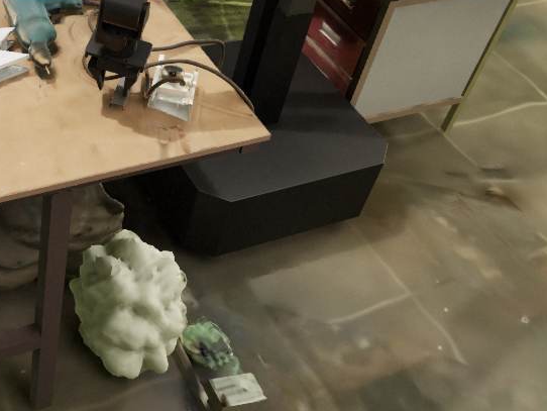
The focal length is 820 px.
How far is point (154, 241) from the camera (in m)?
2.235
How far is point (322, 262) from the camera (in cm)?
227.8
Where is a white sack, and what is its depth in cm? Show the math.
Pixel: (125, 306)
Edges: (117, 233), (146, 369)
Apparent size = √((146 − 117)² + (369 − 233)²) = 139 px
Actual size ≈ 32.4 cm
Depth = focal length × actual size ÷ apparent size = 820 × 32.4 ÷ 139 = 191.1 cm
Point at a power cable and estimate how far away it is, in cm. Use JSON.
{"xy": [237, 89], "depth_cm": 149.1}
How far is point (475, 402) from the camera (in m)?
2.028
